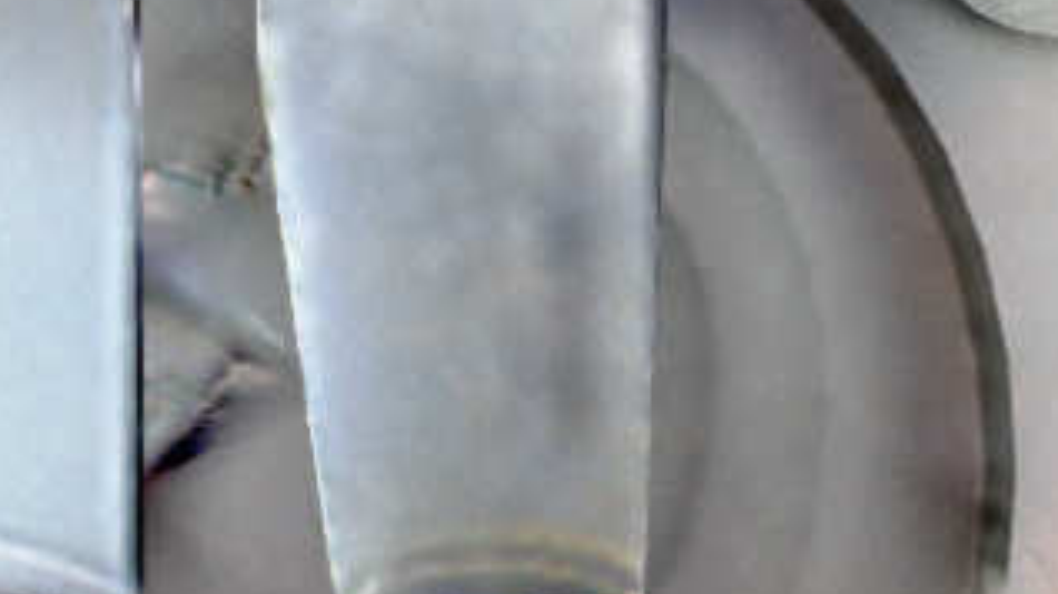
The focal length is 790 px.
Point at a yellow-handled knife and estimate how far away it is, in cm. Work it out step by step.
Location: (448, 372)
Endpoints: (294, 323), (657, 317)
Apparent size = sqrt((657 - 294)^2 + (323 - 317)^2) = 363 px
Physical size: about 4.0 cm
Distance = focal length * physical size / apparent size = 790 * 4.0 / 363 = 8.7 cm
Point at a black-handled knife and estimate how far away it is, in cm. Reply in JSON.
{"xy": [65, 465], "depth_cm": 9.7}
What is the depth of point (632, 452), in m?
0.089
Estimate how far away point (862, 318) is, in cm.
10.8
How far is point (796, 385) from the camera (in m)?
0.128
